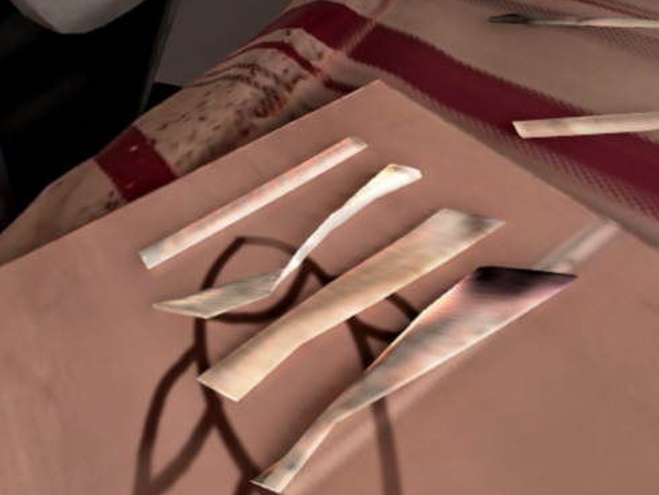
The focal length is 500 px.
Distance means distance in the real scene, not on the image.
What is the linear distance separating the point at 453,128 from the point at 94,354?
11.6 centimetres

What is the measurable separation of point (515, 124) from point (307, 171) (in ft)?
0.235

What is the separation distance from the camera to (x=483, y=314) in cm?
11.1

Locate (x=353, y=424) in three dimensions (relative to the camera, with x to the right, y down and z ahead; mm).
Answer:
(4, 35, 100)

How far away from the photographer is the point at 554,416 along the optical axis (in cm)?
10.0

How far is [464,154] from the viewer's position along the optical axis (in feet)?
0.473

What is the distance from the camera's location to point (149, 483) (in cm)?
9.5

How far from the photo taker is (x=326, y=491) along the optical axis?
94mm

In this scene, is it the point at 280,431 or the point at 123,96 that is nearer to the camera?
the point at 280,431

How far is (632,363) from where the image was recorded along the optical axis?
0.106m

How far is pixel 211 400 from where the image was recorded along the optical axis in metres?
0.104

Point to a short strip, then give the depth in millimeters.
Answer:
(478, 304), 112 millimeters

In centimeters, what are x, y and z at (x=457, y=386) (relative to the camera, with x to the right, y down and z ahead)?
(2.5, 2.8, 10.4)

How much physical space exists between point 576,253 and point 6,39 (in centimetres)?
58.4

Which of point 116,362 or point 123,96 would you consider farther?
point 123,96

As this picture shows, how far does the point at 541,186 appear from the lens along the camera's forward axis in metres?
0.135

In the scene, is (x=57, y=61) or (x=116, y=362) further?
(x=57, y=61)

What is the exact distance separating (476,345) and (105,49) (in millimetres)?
571
